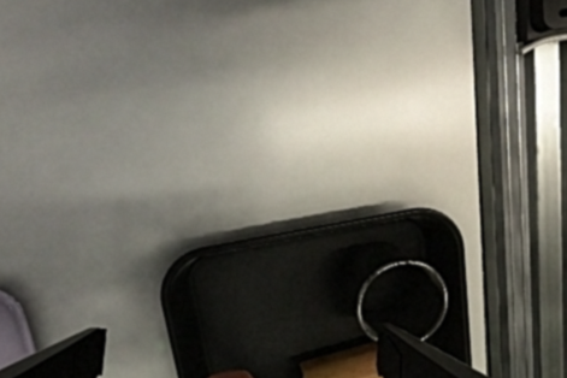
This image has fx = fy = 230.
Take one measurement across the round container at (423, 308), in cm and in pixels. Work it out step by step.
Actual size: about 6.6 cm
Opposite edges: (367, 334), (413, 258)
Size in the image = sqrt((413 - 367)^2 + (334 - 258)^2) = 89 px
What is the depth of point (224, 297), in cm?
20.5
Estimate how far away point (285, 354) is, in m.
0.215
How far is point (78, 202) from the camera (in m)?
0.191
